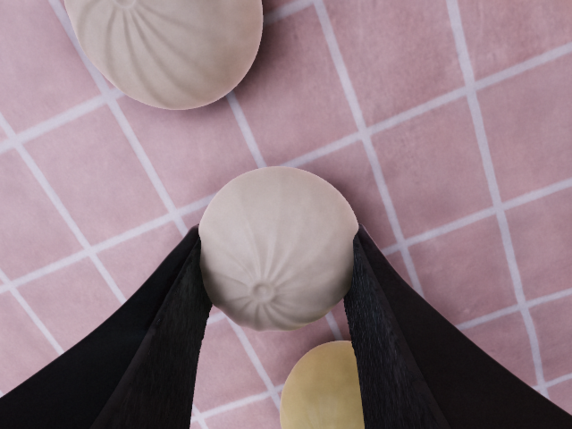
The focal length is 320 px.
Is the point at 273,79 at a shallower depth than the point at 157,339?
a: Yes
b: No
b
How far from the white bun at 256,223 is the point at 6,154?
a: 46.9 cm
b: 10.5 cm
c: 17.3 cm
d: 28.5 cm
b
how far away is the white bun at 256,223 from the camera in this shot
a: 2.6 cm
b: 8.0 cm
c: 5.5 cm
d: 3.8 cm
b
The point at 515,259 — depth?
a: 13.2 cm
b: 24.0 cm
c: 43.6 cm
a
